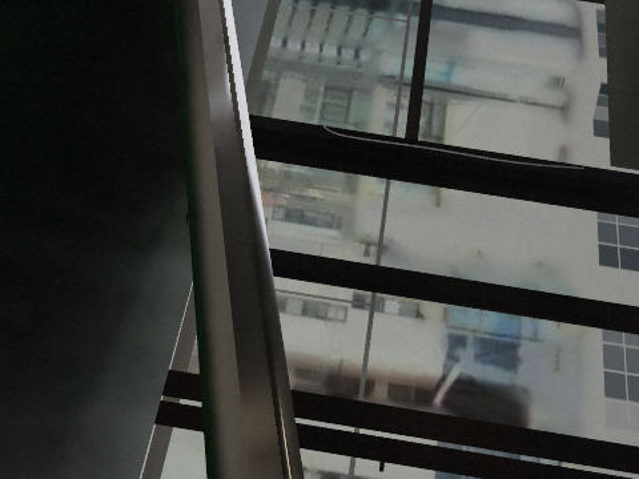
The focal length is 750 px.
> Where along the depth axis is the surface at (57, 323), counting from the camera?
267 mm
> What's the camera depth reading for the surface at (27, 147)?
221 mm
> What is the depth value of the surface at (60, 459)?
291 mm
> How far do you reckon the surface at (95, 345) is from the surface at (60, 459)?
47 mm
> The surface at (108, 323) — depth?
326 mm
> Is the surface at (159, 358) less than 300 mm away from where the picture was taken?
No
> Now find how far the surface at (57, 323) is from the surface at (159, 358).
170 mm
> closer to camera: the surface at (77, 67) or the surface at (95, 345)?
The surface at (77, 67)
